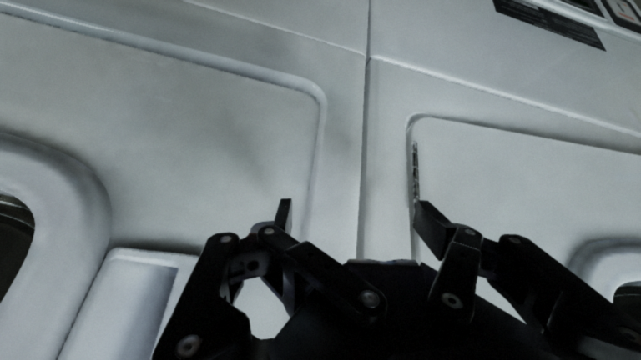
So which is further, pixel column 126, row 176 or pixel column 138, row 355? Pixel column 126, row 176.
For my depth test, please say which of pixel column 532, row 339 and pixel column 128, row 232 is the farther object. Pixel column 128, row 232.
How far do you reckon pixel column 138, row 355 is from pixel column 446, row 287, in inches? 6.7 in.
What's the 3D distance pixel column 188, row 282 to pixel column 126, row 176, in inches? 5.1 in.
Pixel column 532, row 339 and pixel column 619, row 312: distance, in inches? 1.3 in.
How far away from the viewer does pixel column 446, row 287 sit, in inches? 3.0 in.
